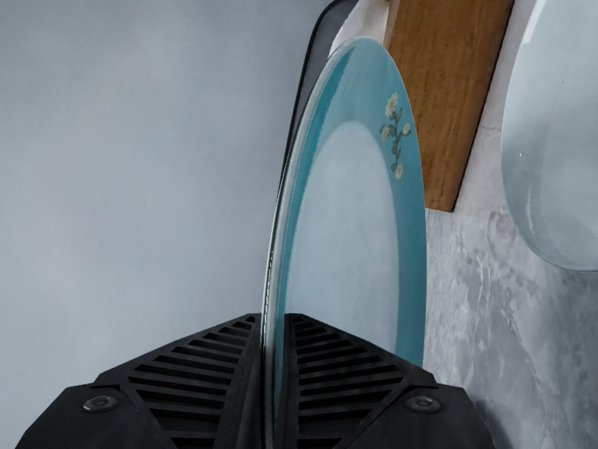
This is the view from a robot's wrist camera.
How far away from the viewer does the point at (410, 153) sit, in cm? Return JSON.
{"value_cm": 24.7}
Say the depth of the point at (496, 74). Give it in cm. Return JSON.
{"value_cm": 43.4}
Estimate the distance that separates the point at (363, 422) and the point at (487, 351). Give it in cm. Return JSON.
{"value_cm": 31.4}
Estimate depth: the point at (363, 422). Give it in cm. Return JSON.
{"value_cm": 7.4}
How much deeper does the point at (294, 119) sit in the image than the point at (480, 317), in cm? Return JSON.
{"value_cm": 55.2}
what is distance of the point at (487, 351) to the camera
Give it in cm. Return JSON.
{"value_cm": 36.0}
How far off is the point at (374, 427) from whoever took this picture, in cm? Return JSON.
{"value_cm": 7.3}
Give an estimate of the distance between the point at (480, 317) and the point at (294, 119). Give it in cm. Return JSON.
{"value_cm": 62.0}
